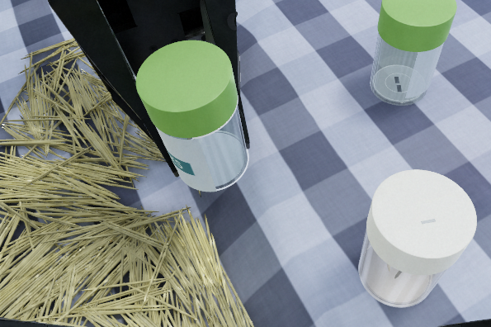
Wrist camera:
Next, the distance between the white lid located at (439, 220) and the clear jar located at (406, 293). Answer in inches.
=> ~2.1 inches
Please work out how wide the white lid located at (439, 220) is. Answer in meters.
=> Close to 0.049 meters.
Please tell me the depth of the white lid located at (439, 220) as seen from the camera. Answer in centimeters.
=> 21.9 centimeters from the camera.
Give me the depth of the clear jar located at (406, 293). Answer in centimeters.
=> Its depth is about 25.1 centimeters.
